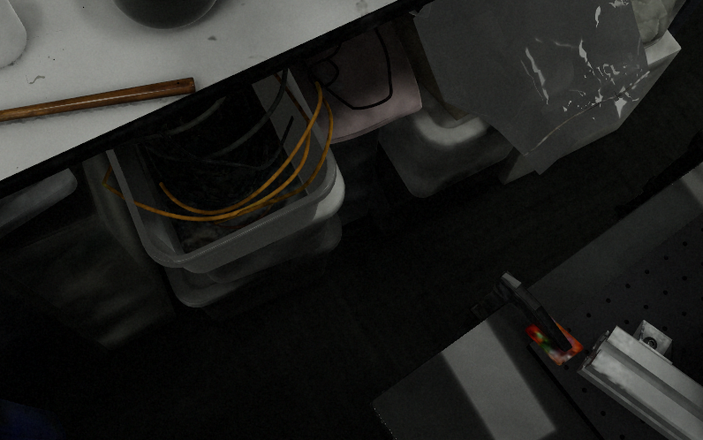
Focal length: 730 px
**Question:** Quick one: the black container seen at column 155, row 3 nearer the lens than the translucent tub seen at column 144, row 223? (Y/N)
**Answer:** Y

**Question:** In terms of depth, which comes first from the camera: the surface at column 351, row 190 or the surface at column 330, row 41?
**Answer:** The surface at column 330, row 41

**Question:** depth from camera for the surface at column 100, row 43
**Answer:** 727 mm

**Question:** Give the depth of the surface at column 664, row 411 relative to the camera.
**Answer:** 640 mm

**Question:** I'm trying to figure out if the surface at column 573, row 330 or the surface at column 297, row 102 is closer to the camera. Which?
**Answer:** The surface at column 573, row 330

**Question:** From this vantage point, how far off is the surface at column 132, row 37?
**Answer:** 731 mm

